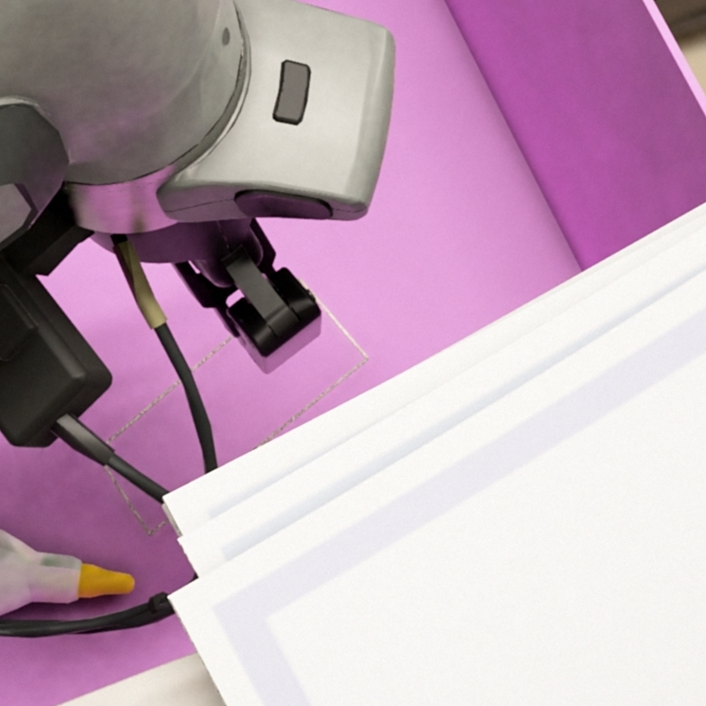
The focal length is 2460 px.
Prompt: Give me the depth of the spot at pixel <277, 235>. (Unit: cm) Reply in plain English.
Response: Roughly 114.8 centimeters from the viewpoint.

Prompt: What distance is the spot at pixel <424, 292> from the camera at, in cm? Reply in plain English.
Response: Roughly 114.0 centimeters from the viewpoint.

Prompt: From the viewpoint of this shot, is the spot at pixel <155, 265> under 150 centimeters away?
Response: yes

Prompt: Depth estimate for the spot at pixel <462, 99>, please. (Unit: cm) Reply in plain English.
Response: Roughly 118.3 centimeters.

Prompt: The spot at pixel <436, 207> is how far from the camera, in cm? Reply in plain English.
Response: Close to 115.9 centimeters.

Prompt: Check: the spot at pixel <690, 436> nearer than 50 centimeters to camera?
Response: no

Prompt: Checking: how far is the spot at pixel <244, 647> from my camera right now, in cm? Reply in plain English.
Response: Its depth is about 67.3 centimeters.

